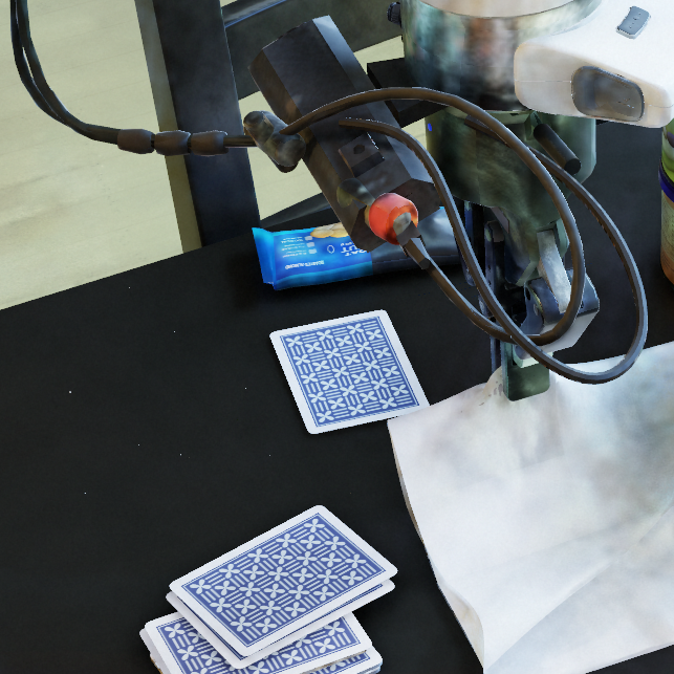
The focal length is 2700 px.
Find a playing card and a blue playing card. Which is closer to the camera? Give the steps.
Playing card: pixel (192, 664), depth ≈ 121.5 cm
Blue playing card: pixel (347, 388), depth ≈ 137.3 cm
Comparison: 121.5 < 137.3
Answer: playing card
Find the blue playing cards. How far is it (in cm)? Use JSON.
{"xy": [236, 585], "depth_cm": 124.8}
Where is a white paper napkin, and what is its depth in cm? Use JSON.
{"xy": [642, 466], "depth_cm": 129.5}
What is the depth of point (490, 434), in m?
1.276
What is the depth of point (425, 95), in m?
1.080
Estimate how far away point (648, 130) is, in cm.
154.7
